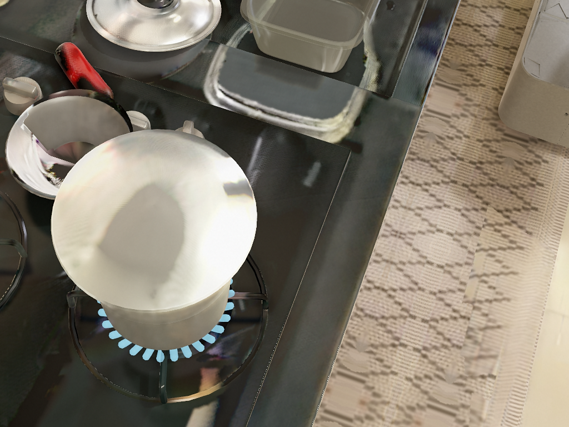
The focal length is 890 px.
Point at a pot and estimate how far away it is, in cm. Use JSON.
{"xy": [193, 209], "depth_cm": 67.2}
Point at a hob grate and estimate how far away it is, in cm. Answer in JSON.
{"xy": [72, 303], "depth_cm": 83.5}
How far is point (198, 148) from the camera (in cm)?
70.6
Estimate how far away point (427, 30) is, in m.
1.040
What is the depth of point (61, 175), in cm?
91.0
